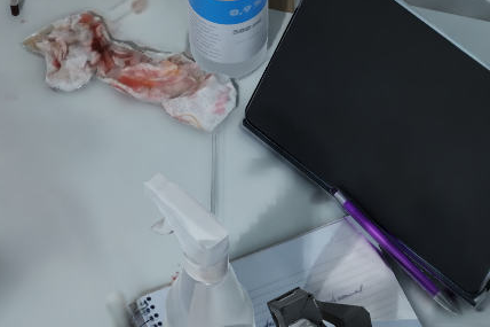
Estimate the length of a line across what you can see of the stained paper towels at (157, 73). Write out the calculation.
Actual size ≈ 19.1 cm
Endpoints: (27, 37), (235, 96)
Size in pixels = sqrt((235 - 27)^2 + (96 - 37)^2) = 216 px
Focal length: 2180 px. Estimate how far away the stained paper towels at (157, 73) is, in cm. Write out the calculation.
Depth = focal length * actual size / size in pixels = 2180 * 19.1 / 216 = 192.8 cm
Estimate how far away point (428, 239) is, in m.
1.813
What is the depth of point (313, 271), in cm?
180.9
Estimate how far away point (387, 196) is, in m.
1.823
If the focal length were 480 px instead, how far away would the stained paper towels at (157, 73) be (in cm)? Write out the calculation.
Depth = focal length * actual size / size in pixels = 480 * 19.1 / 216 = 42.4 cm
